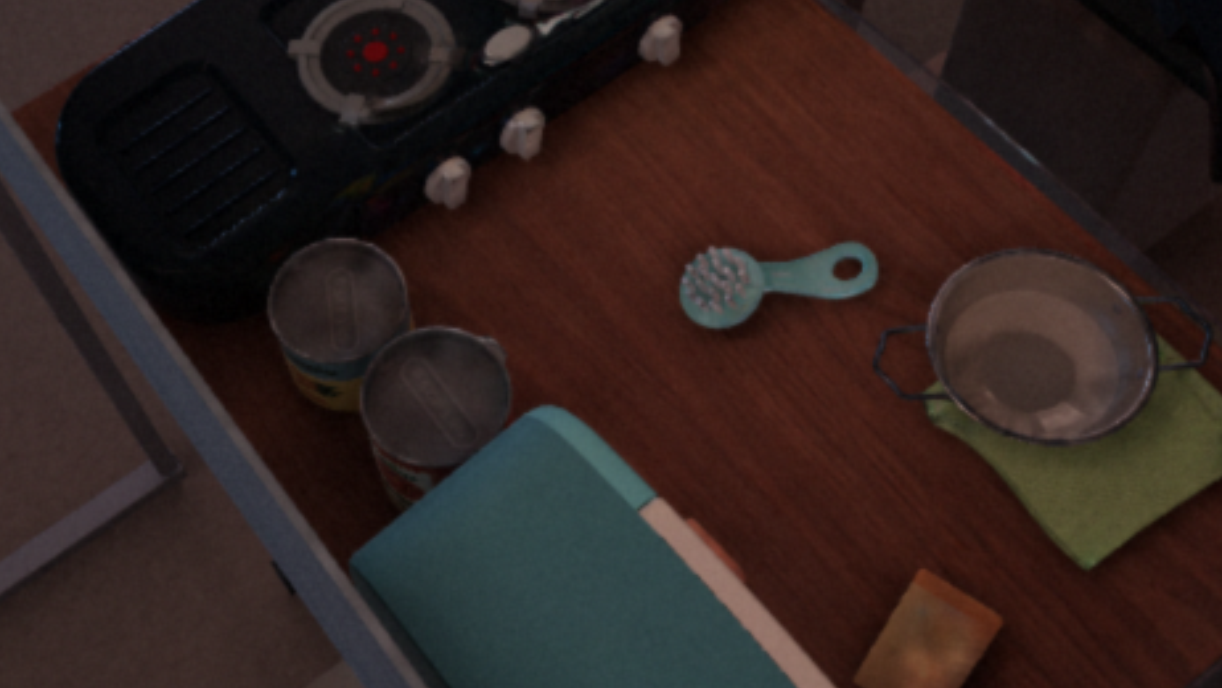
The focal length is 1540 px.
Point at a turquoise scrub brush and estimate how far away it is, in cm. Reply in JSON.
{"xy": [739, 287], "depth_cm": 72.4}
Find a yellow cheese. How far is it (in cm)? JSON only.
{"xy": [929, 654], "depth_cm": 64.6}
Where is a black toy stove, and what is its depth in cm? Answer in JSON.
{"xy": [326, 48], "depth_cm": 80.0}
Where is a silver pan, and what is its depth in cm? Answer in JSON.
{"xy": [1032, 310], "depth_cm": 72.2}
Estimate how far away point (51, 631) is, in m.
1.47
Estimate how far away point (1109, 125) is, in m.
1.08
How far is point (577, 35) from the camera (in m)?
0.79
